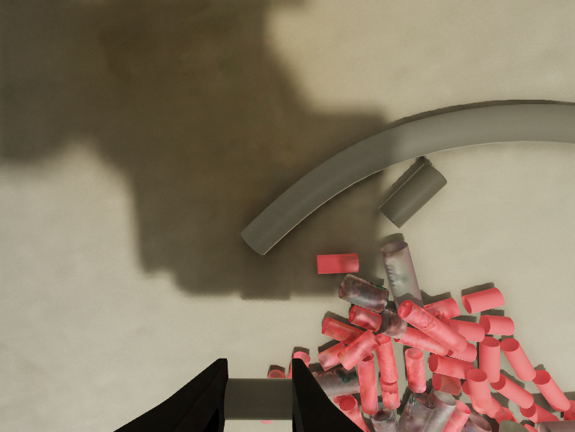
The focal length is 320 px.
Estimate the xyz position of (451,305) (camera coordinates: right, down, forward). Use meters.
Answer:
(0.072, 0.039, 0.139)

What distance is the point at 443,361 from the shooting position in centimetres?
14.6

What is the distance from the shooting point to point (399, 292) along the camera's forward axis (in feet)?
0.442

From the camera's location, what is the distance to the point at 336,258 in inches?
5.34

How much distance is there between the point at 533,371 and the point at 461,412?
3.8 cm

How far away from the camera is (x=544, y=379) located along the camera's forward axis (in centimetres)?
15.4

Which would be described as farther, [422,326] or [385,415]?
[385,415]

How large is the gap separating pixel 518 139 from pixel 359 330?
10.2cm

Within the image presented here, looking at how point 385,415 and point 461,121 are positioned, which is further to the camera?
point 385,415

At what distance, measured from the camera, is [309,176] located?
12.7cm

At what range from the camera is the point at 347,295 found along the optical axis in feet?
0.440

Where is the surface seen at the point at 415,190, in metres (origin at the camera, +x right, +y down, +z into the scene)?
(0.050, -0.010, 0.124)

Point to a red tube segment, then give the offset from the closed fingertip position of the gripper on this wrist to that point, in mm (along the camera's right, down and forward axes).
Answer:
[481, 401], offset (94, 29, 34)

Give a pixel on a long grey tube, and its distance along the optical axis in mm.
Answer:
[288, 208], 128 mm

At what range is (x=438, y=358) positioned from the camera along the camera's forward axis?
147 millimetres

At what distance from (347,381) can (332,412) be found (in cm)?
8.9

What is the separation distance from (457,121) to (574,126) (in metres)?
0.043

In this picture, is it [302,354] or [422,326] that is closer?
[422,326]

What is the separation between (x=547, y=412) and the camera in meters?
0.153
